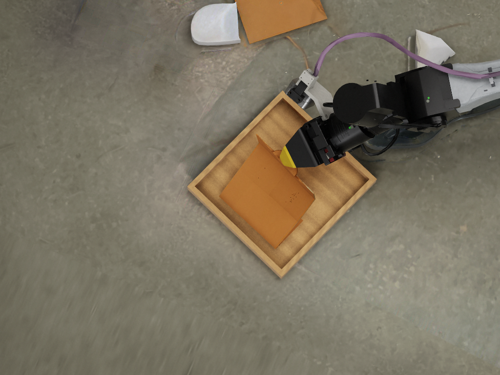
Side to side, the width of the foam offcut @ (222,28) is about 7 cm.
